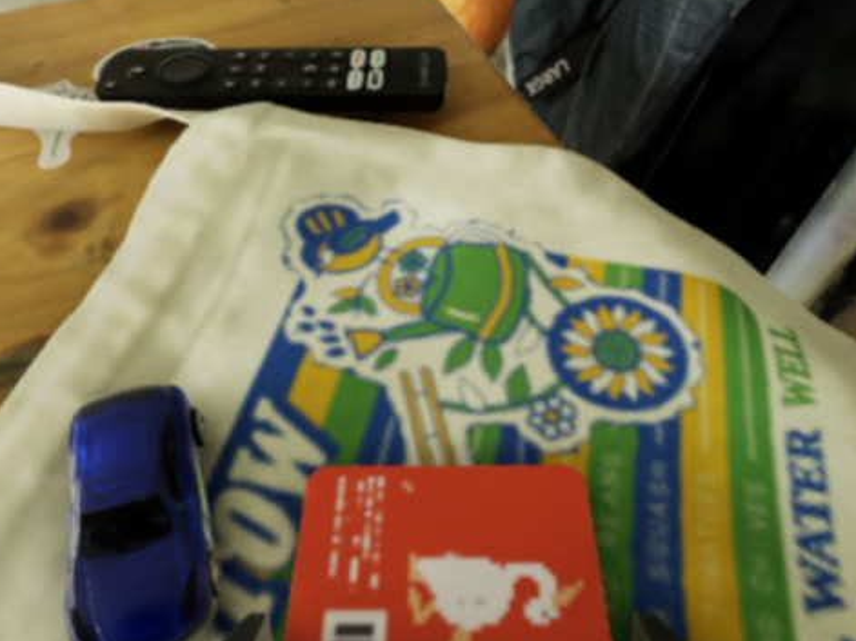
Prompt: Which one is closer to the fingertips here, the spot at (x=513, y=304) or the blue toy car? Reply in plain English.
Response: the blue toy car

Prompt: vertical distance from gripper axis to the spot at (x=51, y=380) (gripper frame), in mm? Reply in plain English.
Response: You need 34 millimeters up.

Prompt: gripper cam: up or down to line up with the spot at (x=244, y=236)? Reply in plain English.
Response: Up, in the camera frame.

